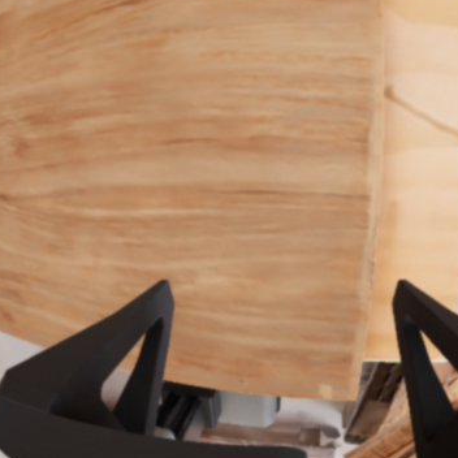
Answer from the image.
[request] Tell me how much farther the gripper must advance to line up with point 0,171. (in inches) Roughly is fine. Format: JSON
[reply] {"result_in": 3}
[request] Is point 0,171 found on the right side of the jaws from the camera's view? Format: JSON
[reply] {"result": false}
